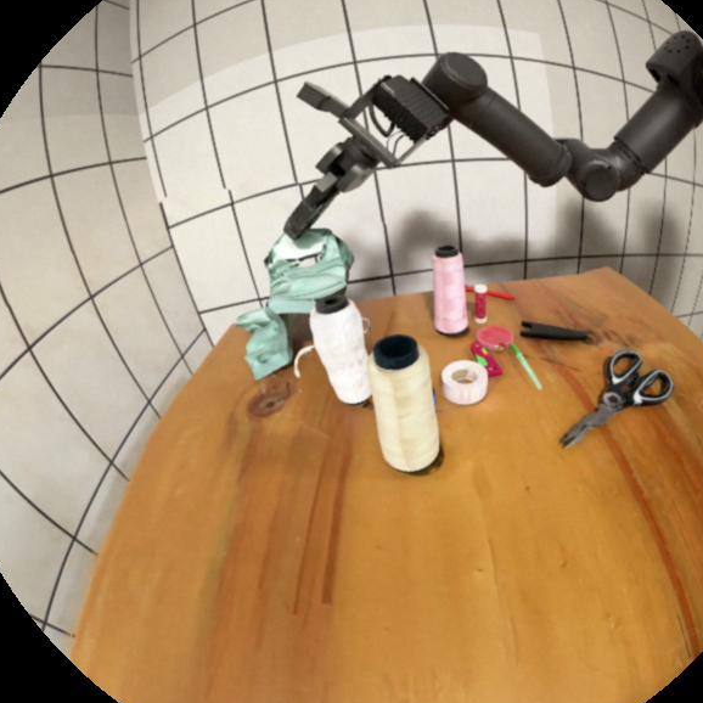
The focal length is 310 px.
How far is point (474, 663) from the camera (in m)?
0.119
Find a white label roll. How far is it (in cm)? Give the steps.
Location: (449, 380)
Edges: (441, 381), (487, 381)
Size in pixels = 487 - 441 = 46 px
True size ≈ 5.2 cm
Depth = focal length × true size / size in pixels = 310 × 5.2 / 46 = 35.0 cm
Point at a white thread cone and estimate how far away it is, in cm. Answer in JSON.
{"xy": [344, 372], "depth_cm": 32.3}
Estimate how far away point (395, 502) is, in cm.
24.7
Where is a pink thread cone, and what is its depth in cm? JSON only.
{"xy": [453, 265], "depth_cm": 39.1}
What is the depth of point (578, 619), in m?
0.123
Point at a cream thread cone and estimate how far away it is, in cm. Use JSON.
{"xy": [411, 378], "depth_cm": 21.1}
